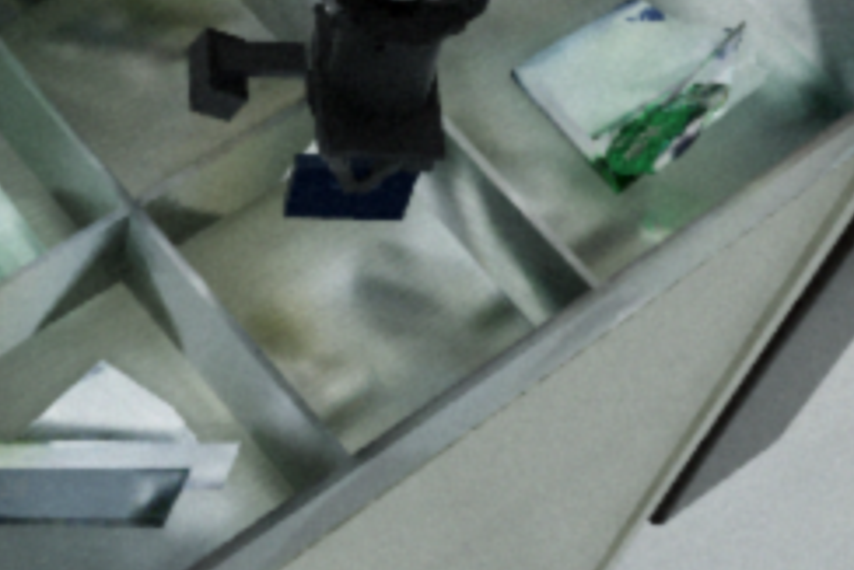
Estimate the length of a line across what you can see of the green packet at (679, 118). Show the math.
Real span ≈ 9.0 cm
Edges: (616, 171), (721, 84)
Span in pixels = √((721 − 616)² + (171 − 84)²) = 136 px
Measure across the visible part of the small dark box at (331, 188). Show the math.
Real span ≈ 7.5 cm
Edges: (287, 183), (409, 198)
Span in pixels = √((409 − 287)² + (198 − 183)²) = 123 px
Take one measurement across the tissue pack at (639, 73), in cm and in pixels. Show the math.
Real span ≈ 13.0 cm
Edges: (563, 133), (704, 24)
Span in pixels = √((704 − 563)² + (133 − 24)²) = 178 px
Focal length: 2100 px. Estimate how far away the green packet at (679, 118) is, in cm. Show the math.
Distance from the camera = focal length × real span / span in pixels = 2100 × 9.0 / 136 = 139.0 cm
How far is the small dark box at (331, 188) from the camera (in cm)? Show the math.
Distance from the camera = focal length × real span / span in pixels = 2100 × 7.5 / 123 = 128.0 cm
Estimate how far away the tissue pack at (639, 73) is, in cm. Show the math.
Distance from the camera = focal length × real span / span in pixels = 2100 × 13.0 / 178 = 153.4 cm
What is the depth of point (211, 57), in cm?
112.8
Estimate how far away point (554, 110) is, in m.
1.460
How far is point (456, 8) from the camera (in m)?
1.096
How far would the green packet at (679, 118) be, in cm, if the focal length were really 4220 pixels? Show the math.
Distance from the camera = focal length × real span / span in pixels = 4220 × 9.0 / 136 = 279.3 cm
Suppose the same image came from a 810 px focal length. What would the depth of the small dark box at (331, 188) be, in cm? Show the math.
Distance from the camera = focal length × real span / span in pixels = 810 × 7.5 / 123 = 49.4 cm
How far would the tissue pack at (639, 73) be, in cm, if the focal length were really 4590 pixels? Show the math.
Distance from the camera = focal length × real span / span in pixels = 4590 × 13.0 / 178 = 335.2 cm
